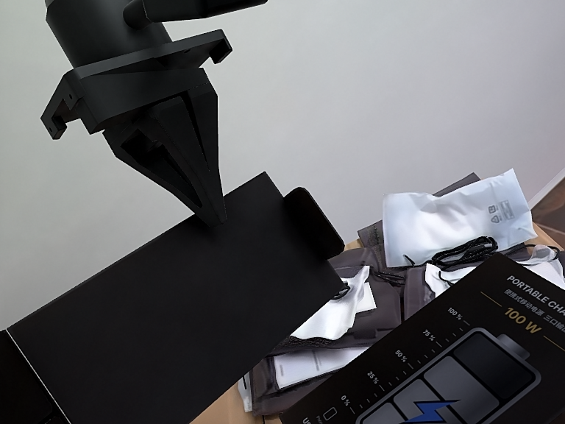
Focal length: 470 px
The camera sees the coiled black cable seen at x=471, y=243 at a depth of 63.3 cm.
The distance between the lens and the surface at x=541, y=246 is 57.8 cm.
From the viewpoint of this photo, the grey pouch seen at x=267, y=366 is 62.9 cm away.
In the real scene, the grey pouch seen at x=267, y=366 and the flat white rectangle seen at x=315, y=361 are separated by 6.8 cm, point to point.
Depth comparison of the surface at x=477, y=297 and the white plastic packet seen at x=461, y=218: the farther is the white plastic packet seen at x=461, y=218.
